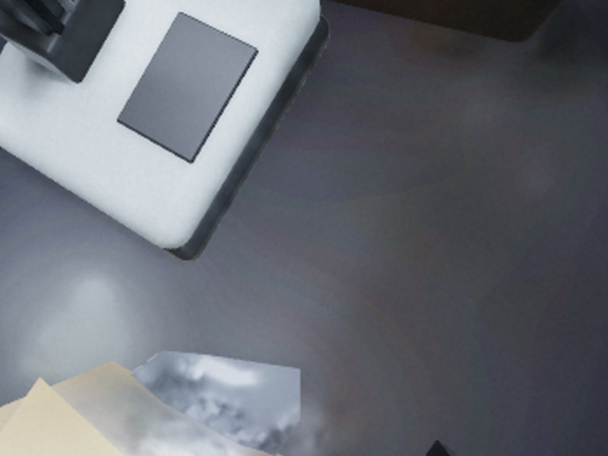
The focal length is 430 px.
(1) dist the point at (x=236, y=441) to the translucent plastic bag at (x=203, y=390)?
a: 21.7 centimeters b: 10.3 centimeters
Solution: b: 10.3 centimeters
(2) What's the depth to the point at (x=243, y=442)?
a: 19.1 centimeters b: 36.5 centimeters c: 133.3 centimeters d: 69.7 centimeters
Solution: d: 69.7 centimeters
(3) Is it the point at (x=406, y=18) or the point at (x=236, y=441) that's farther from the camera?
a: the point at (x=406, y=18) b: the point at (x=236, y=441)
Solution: a: the point at (x=406, y=18)
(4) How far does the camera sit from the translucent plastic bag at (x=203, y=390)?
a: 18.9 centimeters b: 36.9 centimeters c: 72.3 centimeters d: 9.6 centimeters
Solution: c: 72.3 centimeters
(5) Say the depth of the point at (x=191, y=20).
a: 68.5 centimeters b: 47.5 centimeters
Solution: a: 68.5 centimeters
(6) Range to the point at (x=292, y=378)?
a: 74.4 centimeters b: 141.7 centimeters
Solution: a: 74.4 centimeters
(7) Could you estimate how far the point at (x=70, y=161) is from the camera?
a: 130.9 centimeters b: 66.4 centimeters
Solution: b: 66.4 centimeters
